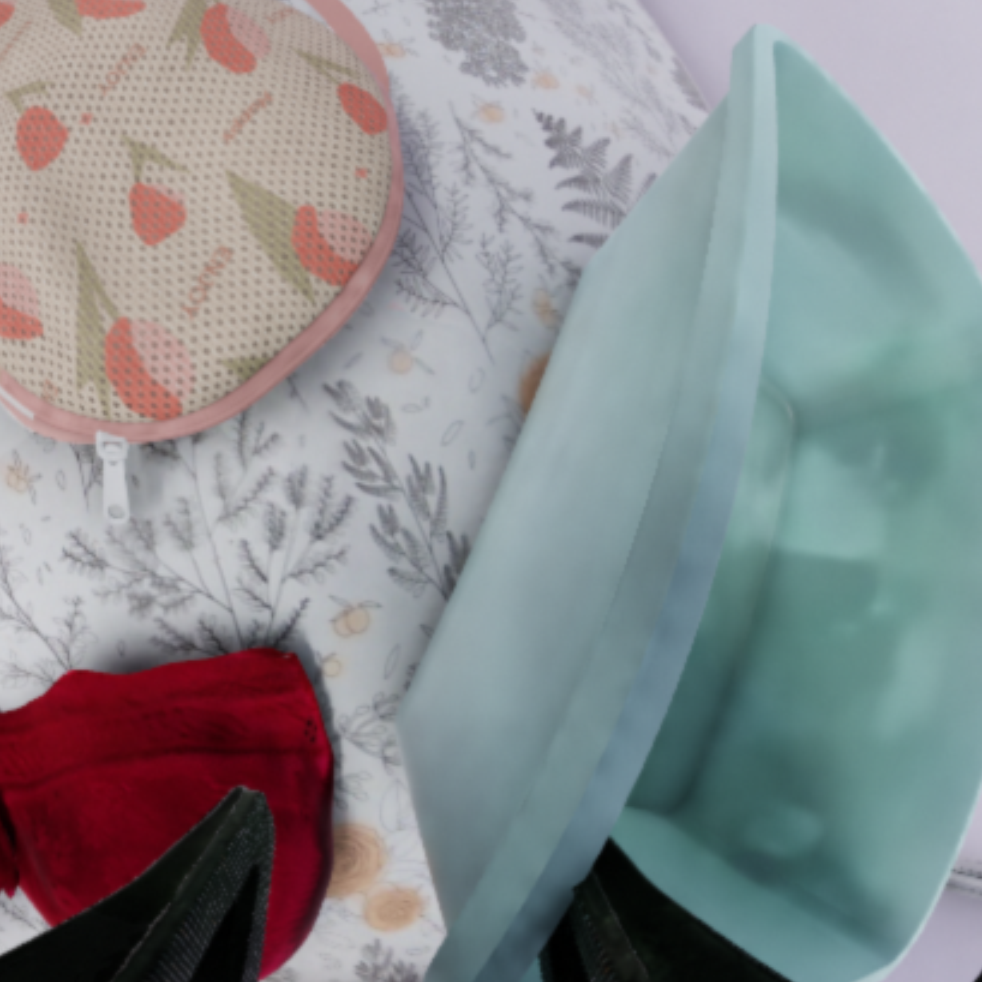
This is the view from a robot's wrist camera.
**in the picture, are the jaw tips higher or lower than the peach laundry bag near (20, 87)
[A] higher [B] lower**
[B]

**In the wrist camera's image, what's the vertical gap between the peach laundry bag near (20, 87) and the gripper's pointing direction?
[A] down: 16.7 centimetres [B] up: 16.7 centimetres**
[B]

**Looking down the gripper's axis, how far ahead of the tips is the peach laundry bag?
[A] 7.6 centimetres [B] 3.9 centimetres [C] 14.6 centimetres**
[A]

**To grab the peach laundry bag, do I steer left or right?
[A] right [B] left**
[B]

